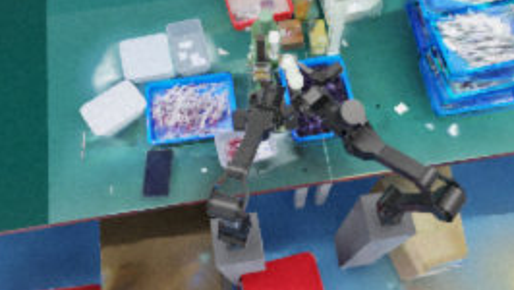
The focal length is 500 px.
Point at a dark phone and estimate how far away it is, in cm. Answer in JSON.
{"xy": [151, 188], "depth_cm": 150.3}
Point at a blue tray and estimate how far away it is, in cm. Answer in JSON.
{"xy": [165, 84], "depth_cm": 159.3}
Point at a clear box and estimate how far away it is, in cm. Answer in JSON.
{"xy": [184, 28], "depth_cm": 166.4}
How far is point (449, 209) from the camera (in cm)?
110.3
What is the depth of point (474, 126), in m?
1.582
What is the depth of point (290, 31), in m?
1.647
